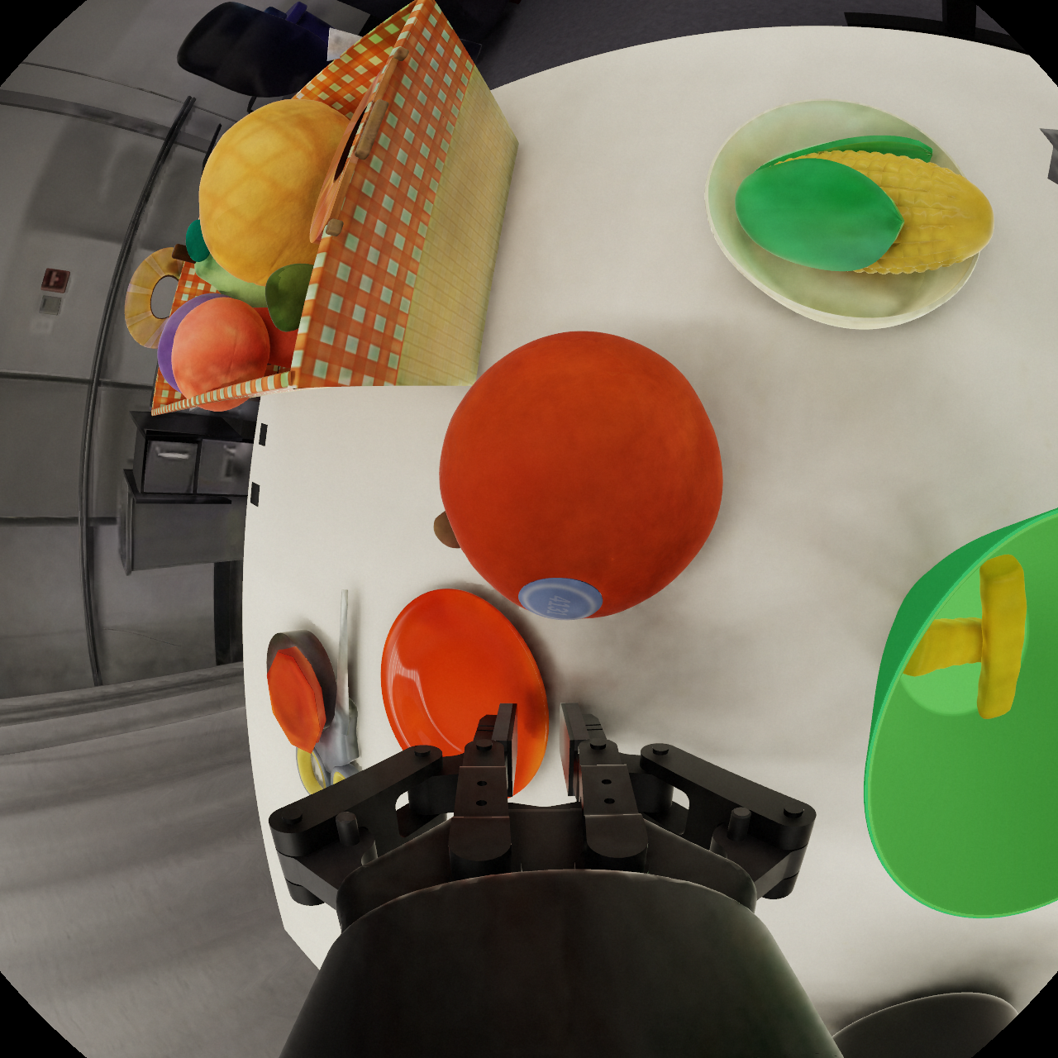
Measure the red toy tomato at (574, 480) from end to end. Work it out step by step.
Actual size: about 7.2 cm
Edge pixels: (487, 581), (675, 366)
Size in pixels = sqrt((675 - 487)^2 + (581 - 366)^2) = 286 px
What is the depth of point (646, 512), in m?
0.103
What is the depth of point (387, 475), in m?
0.245
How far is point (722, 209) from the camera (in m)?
0.114
